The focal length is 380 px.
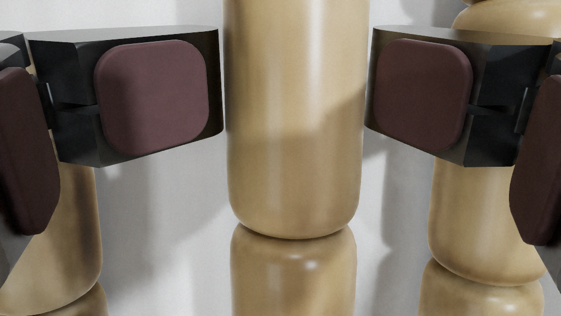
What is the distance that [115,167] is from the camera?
0.181 metres

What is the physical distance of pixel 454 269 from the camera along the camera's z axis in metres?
0.151

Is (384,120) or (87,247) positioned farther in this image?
(87,247)

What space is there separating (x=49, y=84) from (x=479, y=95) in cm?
10.9

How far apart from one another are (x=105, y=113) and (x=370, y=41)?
117mm

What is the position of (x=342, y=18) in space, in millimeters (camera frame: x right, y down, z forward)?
(17, -39, 106)

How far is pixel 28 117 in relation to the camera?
0.072 m

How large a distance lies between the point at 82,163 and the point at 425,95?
9.7cm

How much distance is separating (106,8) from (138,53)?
0.087m

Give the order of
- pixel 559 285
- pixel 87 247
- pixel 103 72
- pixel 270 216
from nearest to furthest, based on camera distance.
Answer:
pixel 559 285
pixel 103 72
pixel 270 216
pixel 87 247

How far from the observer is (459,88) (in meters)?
0.098

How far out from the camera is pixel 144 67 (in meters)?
0.100

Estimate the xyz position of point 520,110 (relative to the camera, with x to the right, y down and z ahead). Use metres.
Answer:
(0.062, -0.012, 0.099)

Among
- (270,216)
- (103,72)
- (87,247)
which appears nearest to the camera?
(103,72)

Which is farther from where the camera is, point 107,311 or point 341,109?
point 107,311

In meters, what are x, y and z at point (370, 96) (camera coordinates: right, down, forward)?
(0.030, -0.021, 0.129)

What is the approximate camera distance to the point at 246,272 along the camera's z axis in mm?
127

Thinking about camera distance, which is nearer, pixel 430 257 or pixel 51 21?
pixel 51 21

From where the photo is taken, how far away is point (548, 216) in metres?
0.065

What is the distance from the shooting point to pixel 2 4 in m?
0.165

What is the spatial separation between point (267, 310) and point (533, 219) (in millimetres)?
85

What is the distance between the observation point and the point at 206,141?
0.584ft

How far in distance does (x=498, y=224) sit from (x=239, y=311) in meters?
0.098
